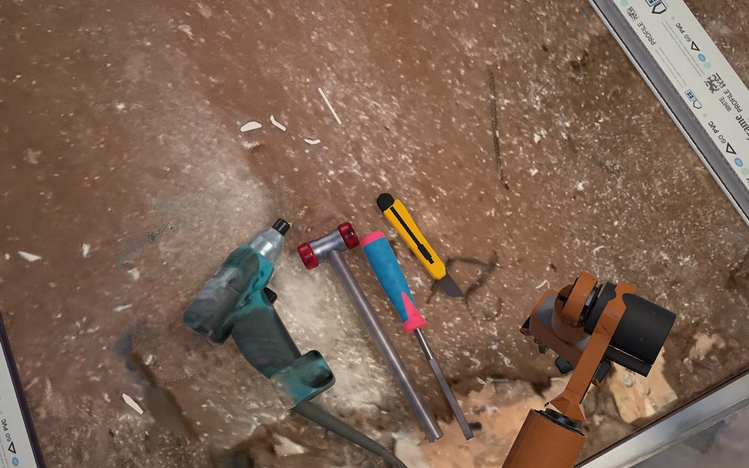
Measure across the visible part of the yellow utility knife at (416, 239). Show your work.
Real span ≈ 15.8 cm
Opposite edges: (381, 193), (461, 296)
Apparent span = sqrt((461 - 381)^2 + (296 - 193)^2) = 130 px
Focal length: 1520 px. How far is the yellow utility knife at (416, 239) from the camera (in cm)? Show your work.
Depth = focal length * real span / apparent span = 1520 * 15.8 / 130 = 184.7 cm
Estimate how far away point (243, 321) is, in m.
1.774
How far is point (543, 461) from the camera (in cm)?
139.7
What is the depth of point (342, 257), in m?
1.804
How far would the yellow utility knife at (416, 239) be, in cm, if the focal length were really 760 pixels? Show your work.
Depth = focal length * real span / apparent span = 760 * 15.8 / 130 = 92.4 cm
